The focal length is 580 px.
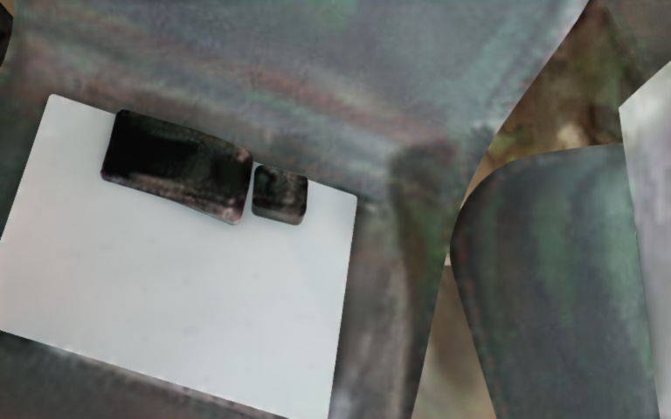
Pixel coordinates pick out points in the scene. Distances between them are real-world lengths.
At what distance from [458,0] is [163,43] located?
0.881 ft

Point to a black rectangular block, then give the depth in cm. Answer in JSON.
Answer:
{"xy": [174, 175], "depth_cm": 49.4}

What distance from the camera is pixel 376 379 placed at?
49.3 centimetres

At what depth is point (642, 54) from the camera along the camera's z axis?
0.687 meters

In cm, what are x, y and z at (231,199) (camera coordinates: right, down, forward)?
(-8.8, -0.8, 48.7)

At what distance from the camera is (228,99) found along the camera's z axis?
21.18 inches

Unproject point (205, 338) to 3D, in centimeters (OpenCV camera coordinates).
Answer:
(-10.5, 10.4, 47.0)

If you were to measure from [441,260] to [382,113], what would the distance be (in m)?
0.145

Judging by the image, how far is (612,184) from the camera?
587mm

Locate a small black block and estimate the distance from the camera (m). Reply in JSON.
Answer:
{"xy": [276, 198], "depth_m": 0.478}

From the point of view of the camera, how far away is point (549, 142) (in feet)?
2.918

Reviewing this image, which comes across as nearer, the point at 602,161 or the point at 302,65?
the point at 302,65

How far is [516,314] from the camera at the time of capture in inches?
21.42

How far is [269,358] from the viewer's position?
47.4cm

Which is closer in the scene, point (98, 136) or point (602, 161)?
point (98, 136)

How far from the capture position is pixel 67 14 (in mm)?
502

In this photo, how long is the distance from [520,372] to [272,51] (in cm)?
36.6

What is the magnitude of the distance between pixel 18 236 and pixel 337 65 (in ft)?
0.968

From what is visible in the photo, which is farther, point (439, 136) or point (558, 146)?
point (558, 146)
